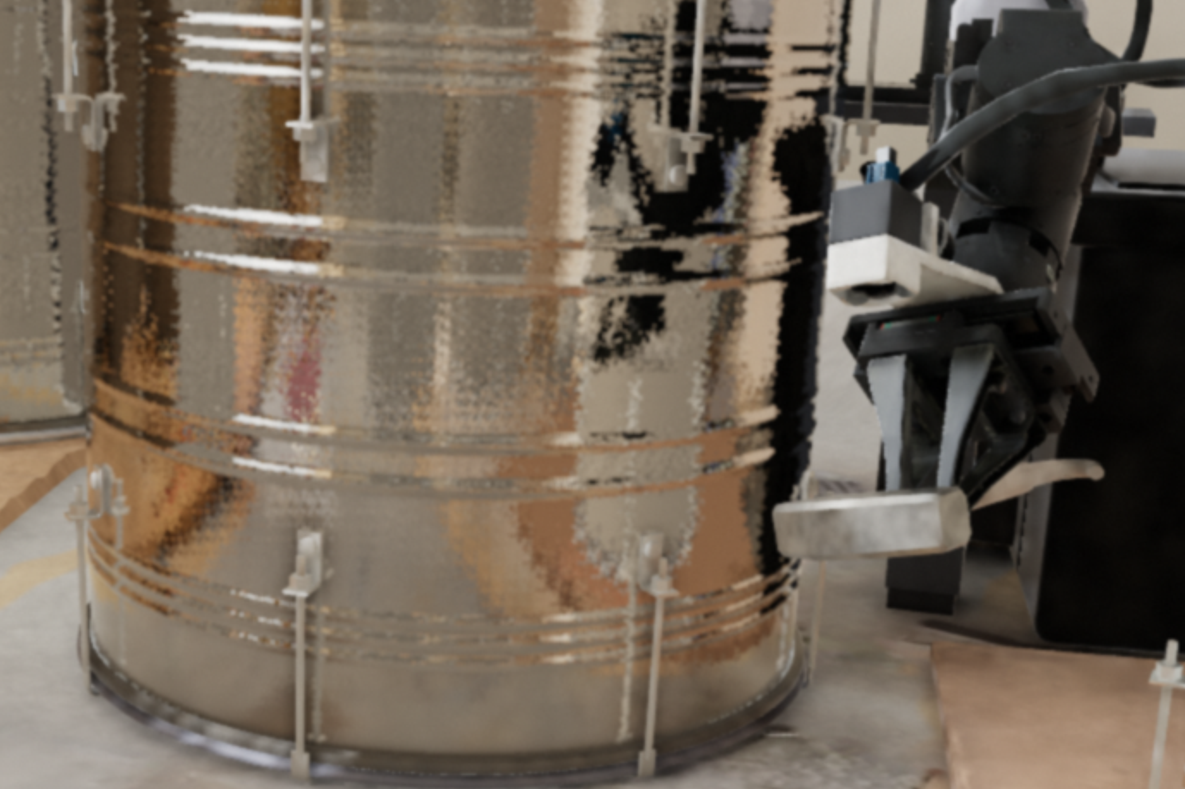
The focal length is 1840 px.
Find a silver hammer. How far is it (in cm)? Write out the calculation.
Location: (829, 526)
Edge pixels: (868, 491), (875, 558)
Size in pixels = sqrt((875 - 868)^2 + (558 - 491)^2) = 67 px
True size ≈ 2.8 cm
Depth = focal length * true size / size in pixels = 1840 * 2.8 / 67 = 76.9 cm
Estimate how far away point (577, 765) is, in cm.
99.1
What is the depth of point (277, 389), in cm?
94.2
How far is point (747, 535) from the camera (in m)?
1.027
